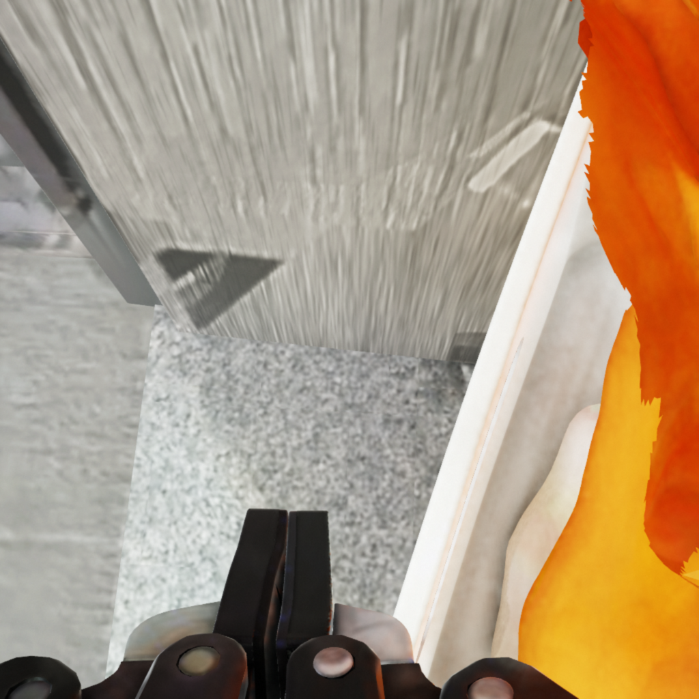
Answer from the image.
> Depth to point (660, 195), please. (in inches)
7 inches
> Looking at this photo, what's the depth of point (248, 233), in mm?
743 millimetres
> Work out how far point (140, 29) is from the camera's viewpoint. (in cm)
49 centimetres
